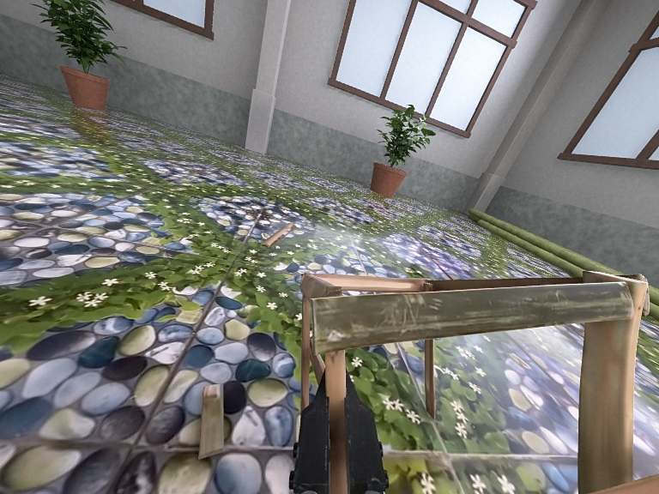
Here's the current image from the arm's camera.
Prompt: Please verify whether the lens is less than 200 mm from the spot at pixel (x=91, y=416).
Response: No.

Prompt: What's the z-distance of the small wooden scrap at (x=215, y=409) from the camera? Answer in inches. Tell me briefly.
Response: The range from the camera to the small wooden scrap at (x=215, y=409) is 11.6 in.

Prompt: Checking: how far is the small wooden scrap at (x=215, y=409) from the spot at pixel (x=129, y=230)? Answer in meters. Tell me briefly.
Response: The small wooden scrap at (x=215, y=409) and the spot at pixel (x=129, y=230) are 0.549 m apart.

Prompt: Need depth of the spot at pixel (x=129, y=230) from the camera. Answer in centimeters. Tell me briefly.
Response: The distance between the lens and the spot at pixel (x=129, y=230) is 60.1 cm.

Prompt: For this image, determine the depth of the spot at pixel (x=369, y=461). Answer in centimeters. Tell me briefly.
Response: The camera sees the spot at pixel (x=369, y=461) at a depth of 8.5 cm.

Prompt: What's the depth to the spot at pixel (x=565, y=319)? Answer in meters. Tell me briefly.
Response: From where the picture was taken, the spot at pixel (x=565, y=319) is about 0.139 m away.

